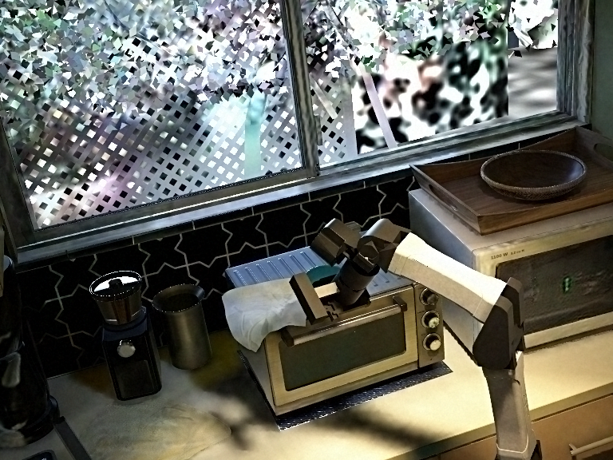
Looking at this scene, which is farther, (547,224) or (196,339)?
(196,339)

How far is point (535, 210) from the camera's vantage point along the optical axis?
5.876 ft

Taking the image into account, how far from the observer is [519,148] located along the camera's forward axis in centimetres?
222.5

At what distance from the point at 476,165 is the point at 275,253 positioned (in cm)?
57.6

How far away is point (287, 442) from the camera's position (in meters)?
1.71

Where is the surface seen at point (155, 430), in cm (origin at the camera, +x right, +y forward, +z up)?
(-34.0, 178.5, -45.1)

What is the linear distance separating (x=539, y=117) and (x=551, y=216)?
2.048 feet

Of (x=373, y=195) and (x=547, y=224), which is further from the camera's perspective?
(x=373, y=195)

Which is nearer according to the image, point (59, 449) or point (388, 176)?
point (59, 449)

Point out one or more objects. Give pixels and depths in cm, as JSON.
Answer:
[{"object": "metal container", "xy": [186, 351], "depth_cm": 196.7}, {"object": "brown wooden dish", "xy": [551, 176], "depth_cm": 198.5}, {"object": "white napkin", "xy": [261, 299], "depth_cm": 174.7}, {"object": "coffee grinder", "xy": [132, 361], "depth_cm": 186.2}]

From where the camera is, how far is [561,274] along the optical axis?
1.80m

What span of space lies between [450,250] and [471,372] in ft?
0.94

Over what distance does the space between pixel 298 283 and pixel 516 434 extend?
45.0 centimetres

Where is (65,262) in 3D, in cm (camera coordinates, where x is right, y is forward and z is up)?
(-58.3, 192.6, -7.8)

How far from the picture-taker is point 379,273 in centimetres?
180.0

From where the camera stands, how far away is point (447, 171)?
207.1 cm

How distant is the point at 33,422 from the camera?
181.1cm

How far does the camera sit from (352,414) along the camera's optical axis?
1.77 m
